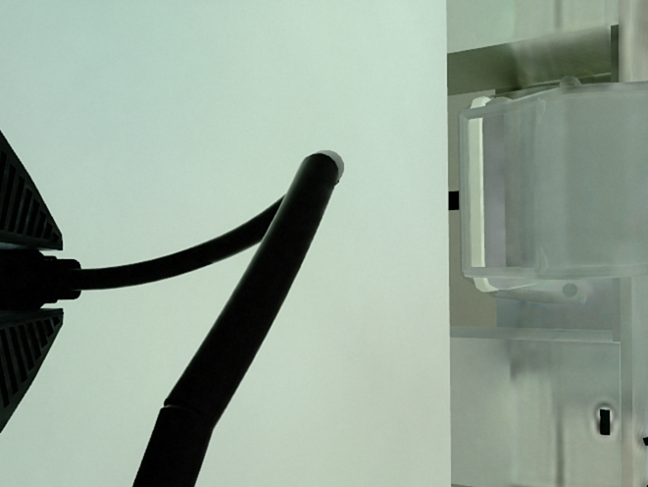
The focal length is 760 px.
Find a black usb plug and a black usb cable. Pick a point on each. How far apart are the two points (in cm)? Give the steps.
Black usb plug: pixel (18, 270), depth ≈ 19.0 cm
Black usb cable: pixel (197, 400), depth ≈ 6.8 cm
Difference in the image plane ≈ 5.9 cm
Depth difference = 19.0 − 6.8 = 12.2 cm
Total distance = √(difference in the image plane² + depth difference²) = √(5.9² + 12.2²) = 13.6 cm
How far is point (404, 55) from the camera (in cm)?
66.9
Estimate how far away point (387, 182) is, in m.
0.638
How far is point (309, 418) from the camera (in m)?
0.525
